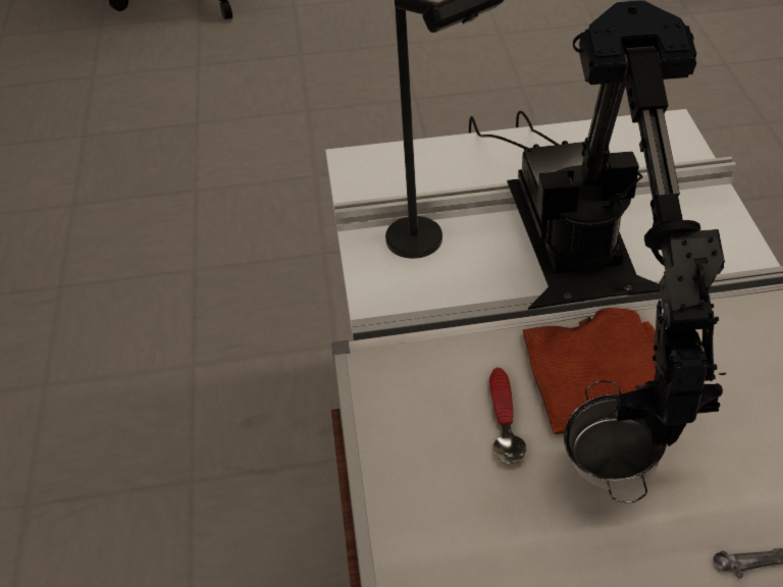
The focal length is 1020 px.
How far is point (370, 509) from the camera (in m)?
1.025
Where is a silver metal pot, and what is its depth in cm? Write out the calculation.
Pixel: (601, 440)
Edge pixels: (577, 407), (648, 478)
Apparent size = sqrt((648 - 577)^2 + (478 - 407)^2) = 100 px
Physical size ≈ 9.9 cm
Depth = focal length * physical size / apparent size = 1020 * 9.9 / 100 = 101.0 cm
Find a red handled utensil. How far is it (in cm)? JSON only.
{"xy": [503, 402], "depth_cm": 110.5}
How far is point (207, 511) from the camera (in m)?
1.900
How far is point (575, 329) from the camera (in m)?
1.180
